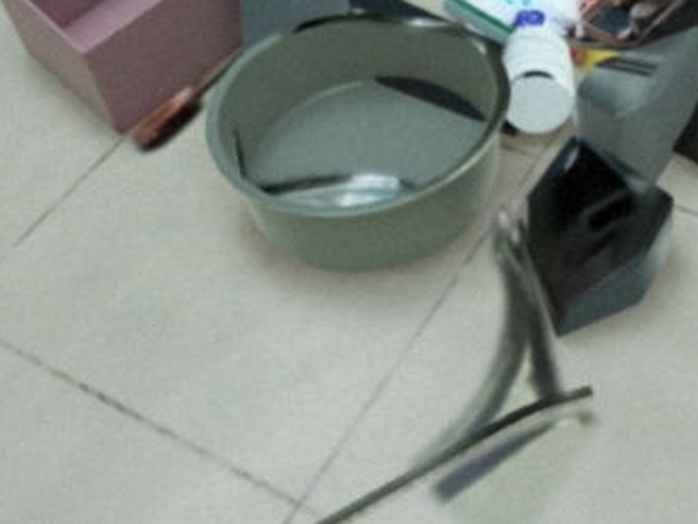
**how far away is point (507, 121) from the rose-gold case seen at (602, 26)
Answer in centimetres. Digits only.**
17.3

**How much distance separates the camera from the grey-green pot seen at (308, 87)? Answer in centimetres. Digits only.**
110.6

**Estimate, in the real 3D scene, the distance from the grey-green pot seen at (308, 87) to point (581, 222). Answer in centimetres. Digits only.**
33.9

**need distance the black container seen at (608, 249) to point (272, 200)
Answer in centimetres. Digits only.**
28.4

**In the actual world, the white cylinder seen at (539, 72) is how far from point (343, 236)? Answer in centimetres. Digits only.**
24.0

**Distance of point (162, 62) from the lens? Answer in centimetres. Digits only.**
112.7

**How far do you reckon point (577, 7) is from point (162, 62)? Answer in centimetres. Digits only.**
44.2

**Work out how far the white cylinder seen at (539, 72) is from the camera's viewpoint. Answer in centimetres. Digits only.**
97.8

